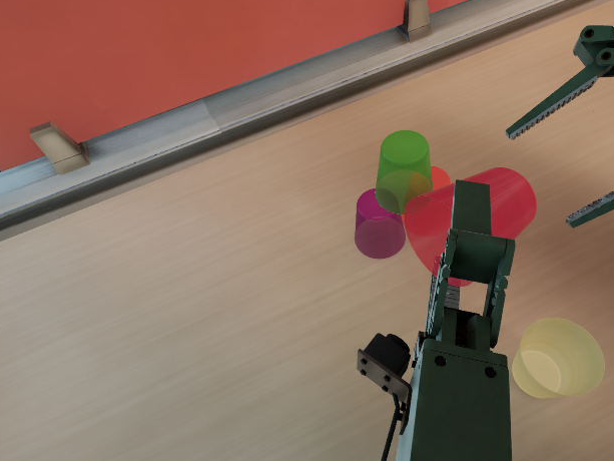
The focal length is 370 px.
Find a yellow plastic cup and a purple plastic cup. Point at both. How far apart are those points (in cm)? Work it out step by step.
Yellow plastic cup: at (541, 371), depth ≈ 44.2 cm
Purple plastic cup: at (376, 233), depth ≈ 50.1 cm
Gap across the image ≈ 25.3 cm
Depth gap = 50.1 - 44.2 = 5.9 cm
Straight-line distance = sqrt(gap across the image^2 + depth gap^2) = sqrt(25.3^2 + 5.9^2) = 26.0 cm
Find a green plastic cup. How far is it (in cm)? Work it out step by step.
Pixel: (408, 162)
Opposite edges: (377, 172), (431, 172)
Size in the image = 431 - 377 = 54 px
True size ≈ 6.5 cm
Depth = focal length * true size / size in the image = 370 * 6.5 / 54 = 44.5 cm
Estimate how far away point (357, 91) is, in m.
0.763
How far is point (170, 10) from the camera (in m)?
0.556
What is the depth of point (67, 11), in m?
0.506
